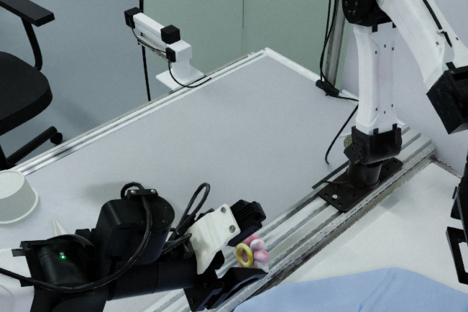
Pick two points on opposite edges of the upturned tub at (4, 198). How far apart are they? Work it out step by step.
Actual size ≈ 11.2 cm
Edges: (0, 171), (18, 225)
Size in the image = sqrt((18 - 0)^2 + (225 - 171)^2) = 57 px
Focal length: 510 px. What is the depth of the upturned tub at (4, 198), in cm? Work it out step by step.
Depth = focal length * actual size / size in the image = 510 * 11.2 / 57 = 100.2 cm
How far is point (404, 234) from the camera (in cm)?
97.4
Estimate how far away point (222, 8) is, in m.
2.13
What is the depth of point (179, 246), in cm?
58.0
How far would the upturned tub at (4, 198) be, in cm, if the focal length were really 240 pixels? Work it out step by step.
Depth = focal length * actual size / size in the image = 240 * 11.2 / 57 = 47.2 cm
